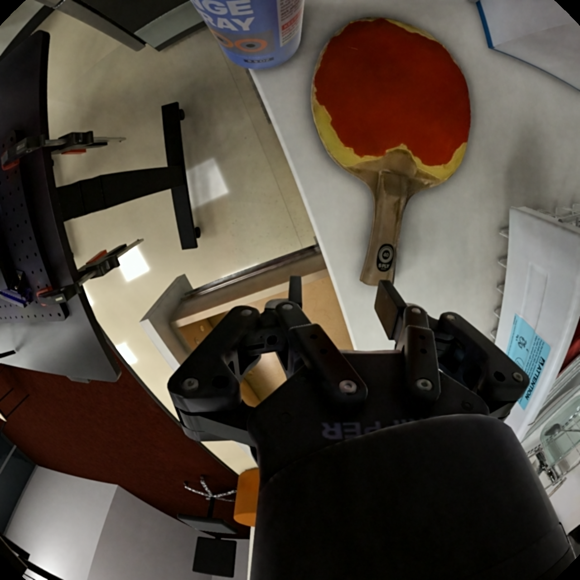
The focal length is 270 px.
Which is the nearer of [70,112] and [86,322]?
[86,322]

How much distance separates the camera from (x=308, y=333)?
9.9 cm

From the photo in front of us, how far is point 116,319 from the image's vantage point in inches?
51.32

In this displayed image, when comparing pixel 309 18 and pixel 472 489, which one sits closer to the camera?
pixel 472 489

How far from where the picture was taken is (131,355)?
4.660 ft

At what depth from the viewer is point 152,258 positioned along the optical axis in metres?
1.147

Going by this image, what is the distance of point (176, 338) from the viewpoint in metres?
0.379

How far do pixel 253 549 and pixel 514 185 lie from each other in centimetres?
34.8

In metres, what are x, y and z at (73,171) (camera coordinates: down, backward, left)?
(-0.576, -0.933, 1.056)

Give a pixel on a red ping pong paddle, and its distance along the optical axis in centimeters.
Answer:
(367,102), 17.5 centimeters

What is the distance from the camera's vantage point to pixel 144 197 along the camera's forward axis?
101.9 cm

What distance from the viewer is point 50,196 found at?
0.245m

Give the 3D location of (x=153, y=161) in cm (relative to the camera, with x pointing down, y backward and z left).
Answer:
(-54.3, -95.1, 57.4)

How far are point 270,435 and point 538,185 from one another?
1.198 feet

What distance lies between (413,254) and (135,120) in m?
1.209

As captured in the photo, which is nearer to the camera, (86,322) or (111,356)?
(86,322)

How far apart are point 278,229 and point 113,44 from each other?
1226 millimetres

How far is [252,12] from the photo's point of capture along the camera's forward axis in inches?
3.26
